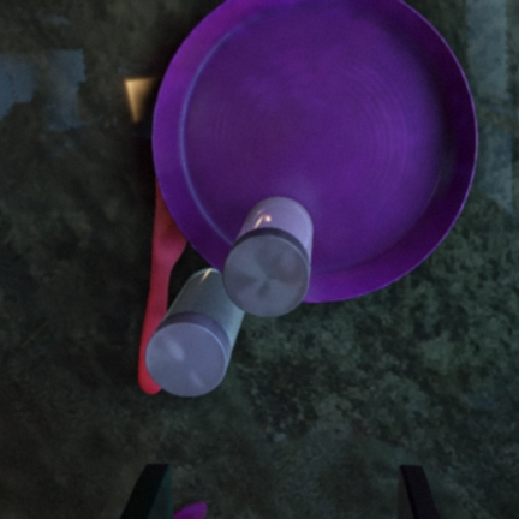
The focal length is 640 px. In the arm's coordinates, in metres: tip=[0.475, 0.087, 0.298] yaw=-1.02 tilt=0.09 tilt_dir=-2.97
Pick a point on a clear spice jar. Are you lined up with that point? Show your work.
Clear spice jar: pixel (272, 209)
Going straight down, the gripper lands at: (306, 263)
Gap right in the picture ≈ -0.018 m
Gap up in the picture ≈ 0.044 m
Picture right, in the arm's axes = (cos(yaw), sin(yaw)) = (cos(-1.02), sin(-1.02)) = (0.523, -0.852)
Picture up, in the arm's axes = (-sin(yaw), cos(yaw)) = (0.852, 0.523)
Move = gap right × picture right + gap up × picture up = -0.018 × (0.523, -0.852) + 0.044 × (0.852, 0.523) = (0.028, 0.038) m
Target = tip + move = (0.475, 0.087) + (0.028, 0.038) = (0.503, 0.125) m
Length of the move = √(0.028² + 0.038²) = 0.047 m
Lined up (within 0.02 m)? 0.047 ≥ 0.02, so no
